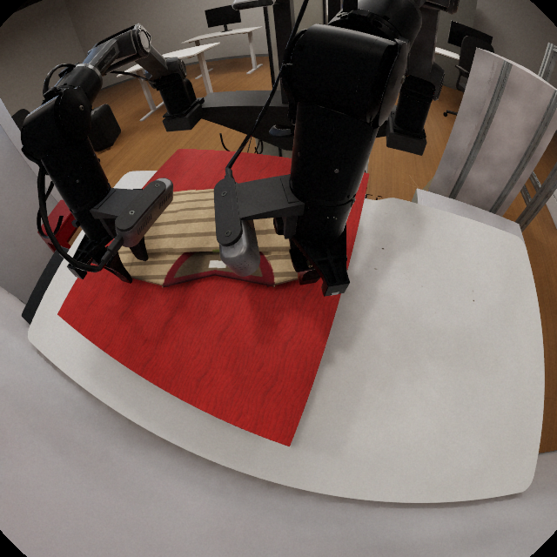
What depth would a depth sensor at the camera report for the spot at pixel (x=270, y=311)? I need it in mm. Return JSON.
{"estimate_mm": 323}

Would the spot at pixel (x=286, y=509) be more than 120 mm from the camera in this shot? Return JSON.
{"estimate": true}

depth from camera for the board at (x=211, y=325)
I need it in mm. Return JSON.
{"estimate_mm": 319}

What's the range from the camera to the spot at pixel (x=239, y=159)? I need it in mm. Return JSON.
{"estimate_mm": 487}

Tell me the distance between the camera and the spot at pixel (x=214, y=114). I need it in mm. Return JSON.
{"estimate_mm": 648}

